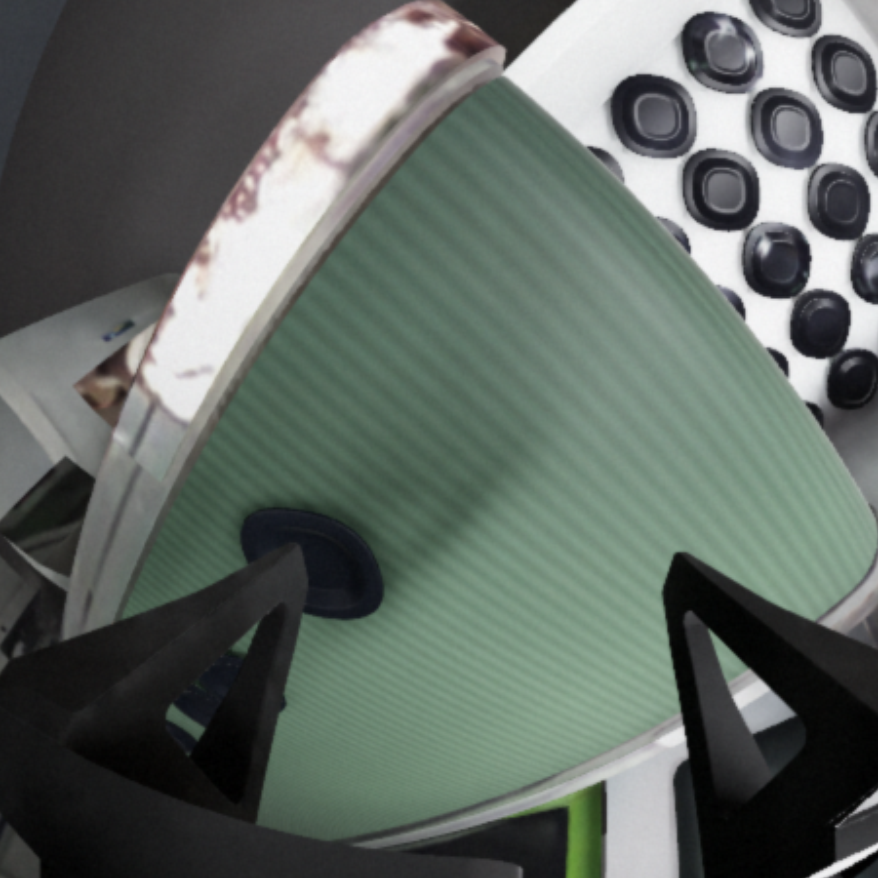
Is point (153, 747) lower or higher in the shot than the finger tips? lower
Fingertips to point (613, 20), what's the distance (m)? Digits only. 0.273
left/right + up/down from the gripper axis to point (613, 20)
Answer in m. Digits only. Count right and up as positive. (0.066, 0.188)
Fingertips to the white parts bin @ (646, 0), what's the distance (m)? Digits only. 0.296
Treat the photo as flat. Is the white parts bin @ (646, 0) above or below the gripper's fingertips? above
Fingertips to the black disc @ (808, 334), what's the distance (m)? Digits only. 0.373
